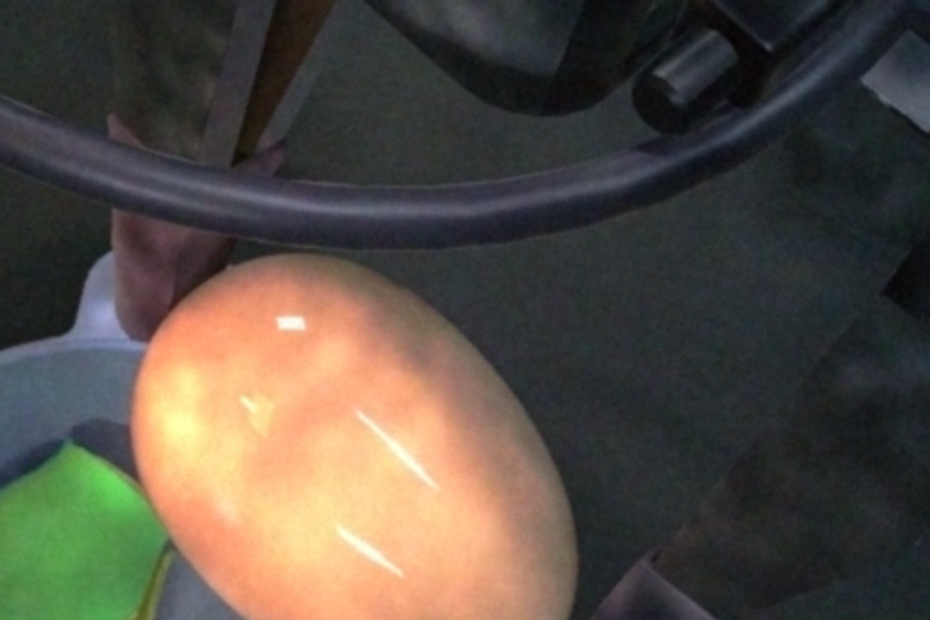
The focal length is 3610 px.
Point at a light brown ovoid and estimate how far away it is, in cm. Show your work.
Position in the image: (310, 463)
Endpoints: (233, 610), (484, 358)
Span in pixels = √((484 - 233)² + (610 - 358)²) = 356 px
Actual span ≈ 4.2 cm
Depth = focal length · actual span / span in pixels = 3610 · 4.2 / 356 = 42.6 cm
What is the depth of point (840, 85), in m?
0.283
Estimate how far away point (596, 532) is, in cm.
74.8
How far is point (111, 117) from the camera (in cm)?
42.4
